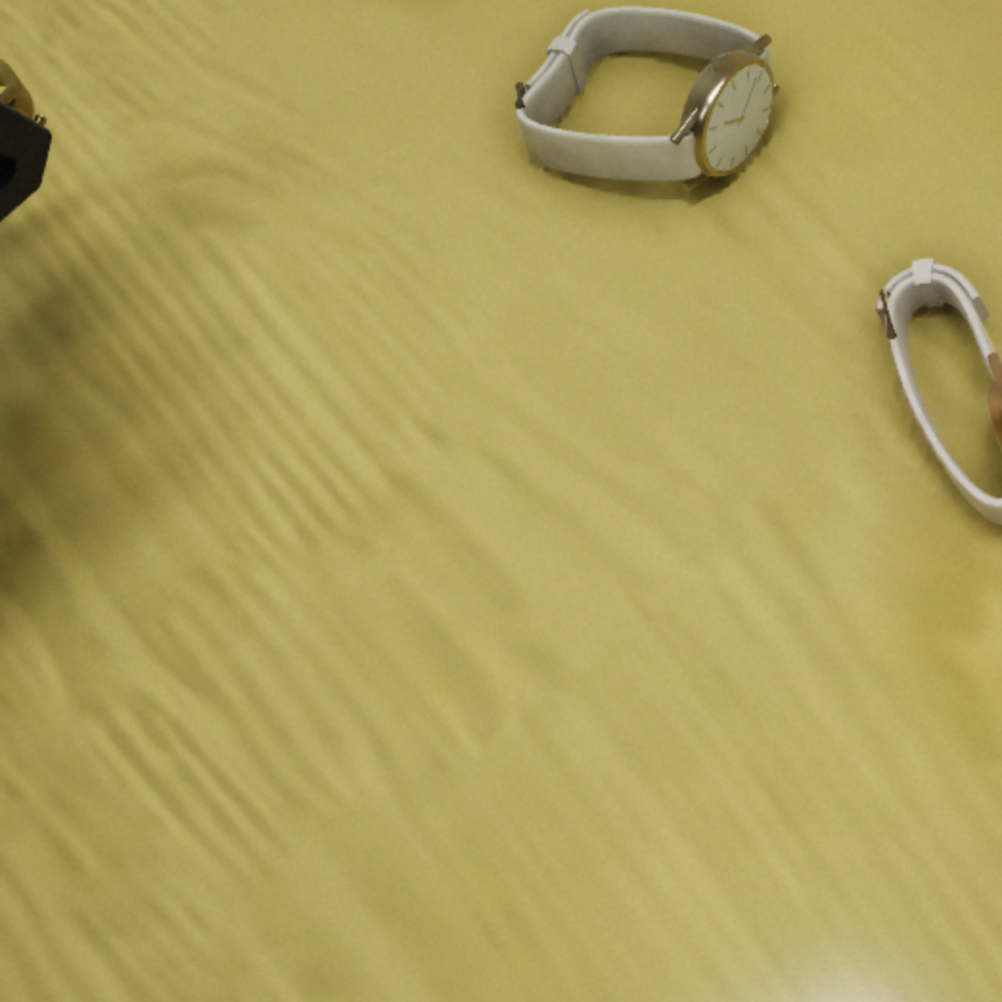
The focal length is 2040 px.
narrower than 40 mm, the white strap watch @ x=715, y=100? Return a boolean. False
